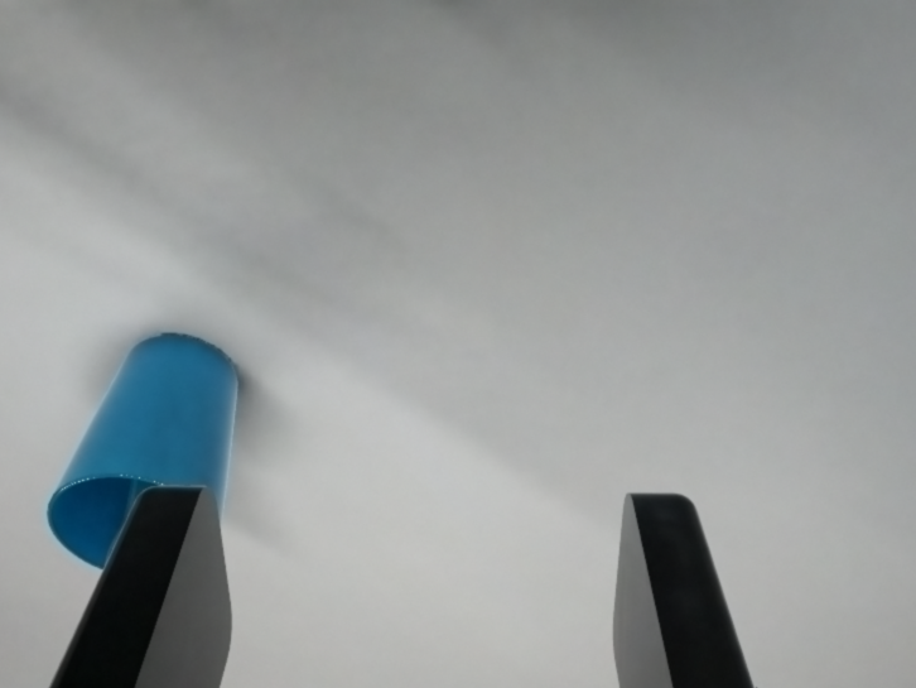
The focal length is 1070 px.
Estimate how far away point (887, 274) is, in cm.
26.8
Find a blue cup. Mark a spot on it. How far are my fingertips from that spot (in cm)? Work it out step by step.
Where the fingertips would meet: pixel (420, 543), depth ≈ 11.7 cm
Blue cup: pixel (154, 386), depth ≈ 26.9 cm
Forward = object depth - fingertip depth = 26.9 - 11.7 = 15.2 cm
Right of the fingertips ≈ -7.3 cm
Down from the fingertips ≈ -1.4 cm
Total distance = √(forward² + right² + down²) = √(15.2² + (-7.3)² + (-1.4)²) = 16.9 cm
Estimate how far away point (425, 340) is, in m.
0.29
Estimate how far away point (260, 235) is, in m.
0.26
